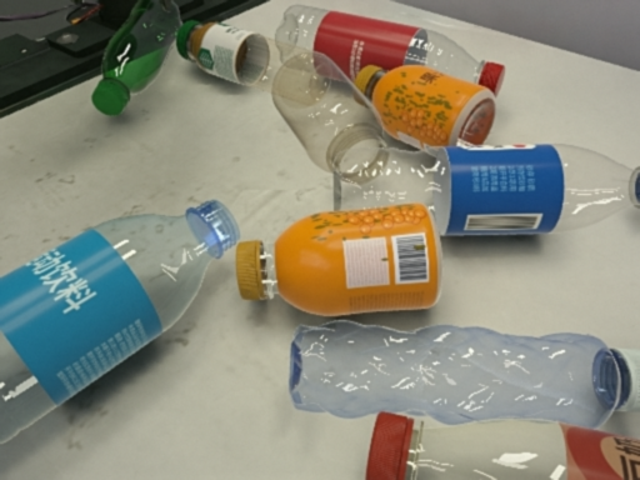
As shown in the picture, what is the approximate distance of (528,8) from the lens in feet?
2.101

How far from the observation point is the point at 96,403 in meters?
0.303

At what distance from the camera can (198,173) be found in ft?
1.488

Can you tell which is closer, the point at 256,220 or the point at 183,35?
the point at 256,220

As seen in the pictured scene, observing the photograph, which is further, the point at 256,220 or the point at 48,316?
the point at 256,220

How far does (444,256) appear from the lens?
14.78 inches

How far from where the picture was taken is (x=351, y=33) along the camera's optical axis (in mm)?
505

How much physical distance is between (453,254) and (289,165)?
0.163 meters

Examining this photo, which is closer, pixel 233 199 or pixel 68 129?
pixel 233 199

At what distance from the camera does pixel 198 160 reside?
1.530 ft

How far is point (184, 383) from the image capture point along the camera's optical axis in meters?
0.310

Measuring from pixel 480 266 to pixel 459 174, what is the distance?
0.068 m

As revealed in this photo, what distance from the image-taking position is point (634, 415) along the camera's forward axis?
11.33 inches

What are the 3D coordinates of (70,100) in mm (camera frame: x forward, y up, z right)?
(548, 144, -257)

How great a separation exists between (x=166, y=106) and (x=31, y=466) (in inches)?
14.11

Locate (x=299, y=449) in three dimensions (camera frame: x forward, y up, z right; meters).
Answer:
(0.280, -0.110, -0.011)
